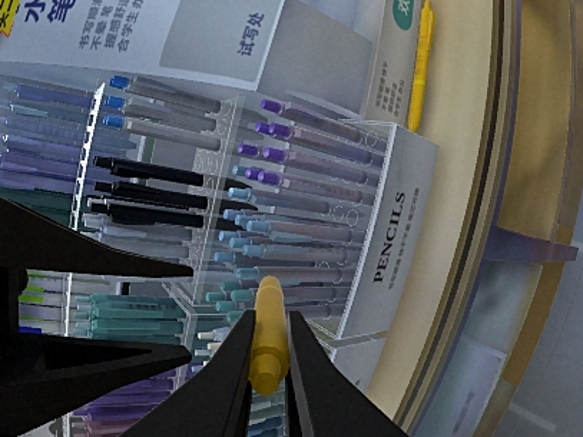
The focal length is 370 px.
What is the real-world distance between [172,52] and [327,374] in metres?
0.242

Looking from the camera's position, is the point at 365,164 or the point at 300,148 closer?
the point at 365,164

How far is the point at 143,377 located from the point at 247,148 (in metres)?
0.174

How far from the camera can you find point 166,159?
1.029 ft

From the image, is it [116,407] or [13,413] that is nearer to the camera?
[13,413]

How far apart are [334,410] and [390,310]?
275mm

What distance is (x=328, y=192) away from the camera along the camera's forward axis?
26.1 cm

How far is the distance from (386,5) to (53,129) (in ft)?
1.035

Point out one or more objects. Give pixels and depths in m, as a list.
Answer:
- bluish-purple pen (43, 128): 0.261 m
- black writing instrument (152, 172): 0.271 m
- purple pen (70, 171): 0.284 m
- yellow pen (268, 300): 0.135 m

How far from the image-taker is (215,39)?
0.240m

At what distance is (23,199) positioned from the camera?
264mm

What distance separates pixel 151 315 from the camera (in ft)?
0.914

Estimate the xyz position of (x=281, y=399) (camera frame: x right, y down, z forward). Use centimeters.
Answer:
(-0.5, 16.4, 31.3)

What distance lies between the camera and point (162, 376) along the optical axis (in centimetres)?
30.1

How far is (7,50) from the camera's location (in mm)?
218

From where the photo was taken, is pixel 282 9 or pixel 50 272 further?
pixel 50 272

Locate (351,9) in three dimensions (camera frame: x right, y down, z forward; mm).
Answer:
(64, -202, 323)

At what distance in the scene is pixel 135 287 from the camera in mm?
322
